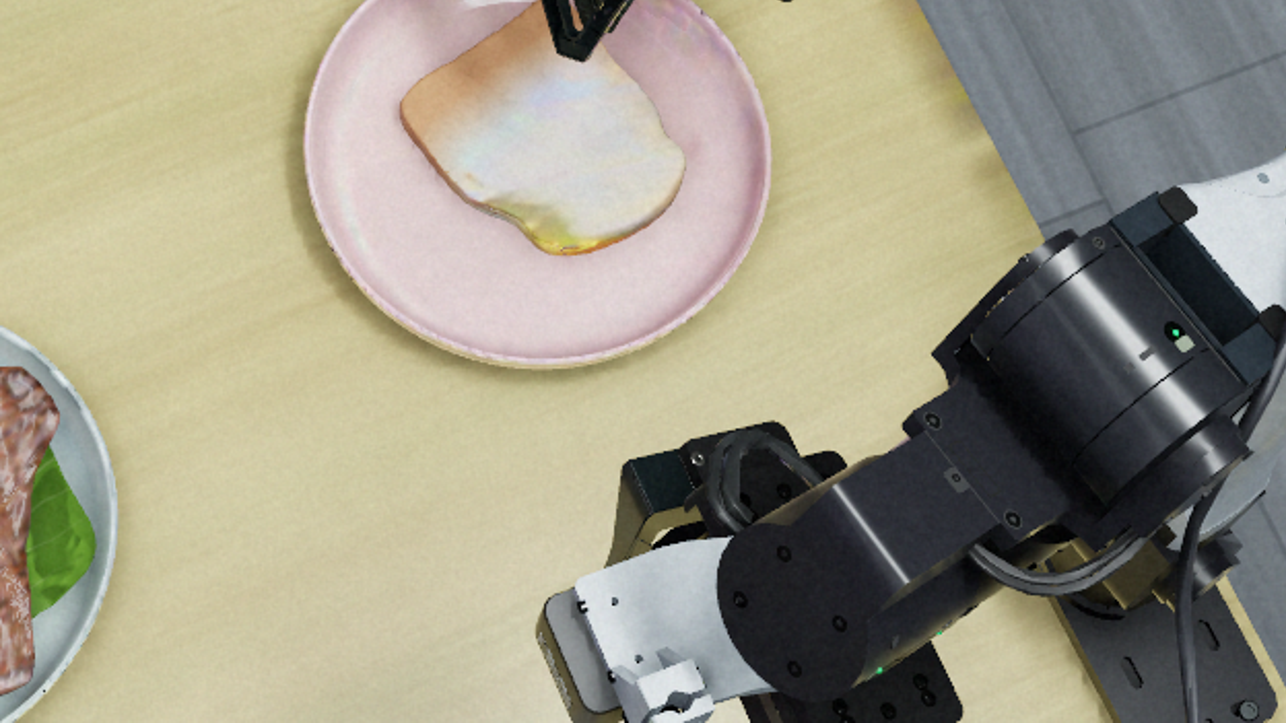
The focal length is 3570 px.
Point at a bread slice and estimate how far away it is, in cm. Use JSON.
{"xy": [611, 171], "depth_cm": 163.3}
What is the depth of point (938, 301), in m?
1.648
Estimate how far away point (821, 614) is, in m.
1.044
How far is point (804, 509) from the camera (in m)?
1.053
